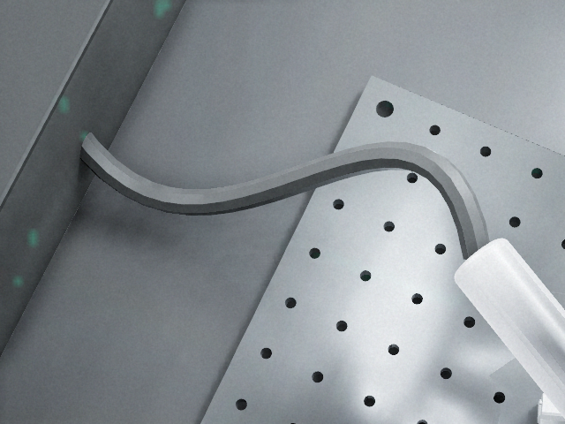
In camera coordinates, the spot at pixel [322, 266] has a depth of six hundred ninety-seven millimetres.
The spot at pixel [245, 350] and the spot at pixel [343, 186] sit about eighty-eight millimetres from each other.
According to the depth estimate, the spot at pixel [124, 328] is seven hundred nine millimetres from the camera.
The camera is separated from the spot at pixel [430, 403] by six hundred seventy-six millimetres.
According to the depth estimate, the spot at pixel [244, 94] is seven hundred thirty-seven millimetres from the camera.
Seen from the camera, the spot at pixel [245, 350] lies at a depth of six hundred eighty-nine millimetres.
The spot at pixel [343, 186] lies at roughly seven hundred seven millimetres from the camera.
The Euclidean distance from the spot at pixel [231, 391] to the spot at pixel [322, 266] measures seventy millimetres.
